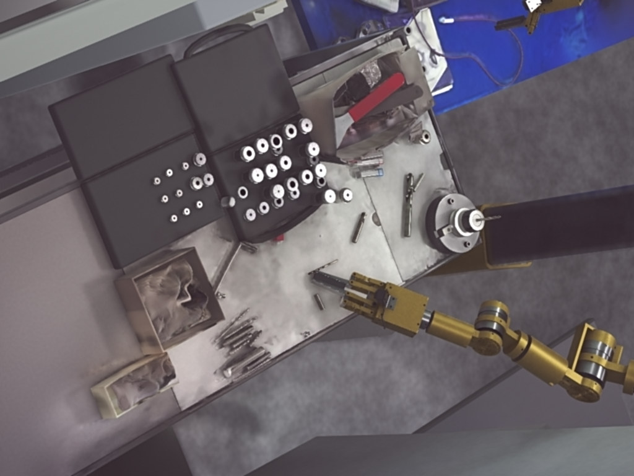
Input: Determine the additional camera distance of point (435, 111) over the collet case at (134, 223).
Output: approx. 0.97 m
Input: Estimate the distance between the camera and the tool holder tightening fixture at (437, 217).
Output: approx. 4.12 m
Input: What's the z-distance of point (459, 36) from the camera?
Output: approx. 4.69 m
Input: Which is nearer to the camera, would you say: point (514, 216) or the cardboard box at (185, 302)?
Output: the cardboard box at (185, 302)
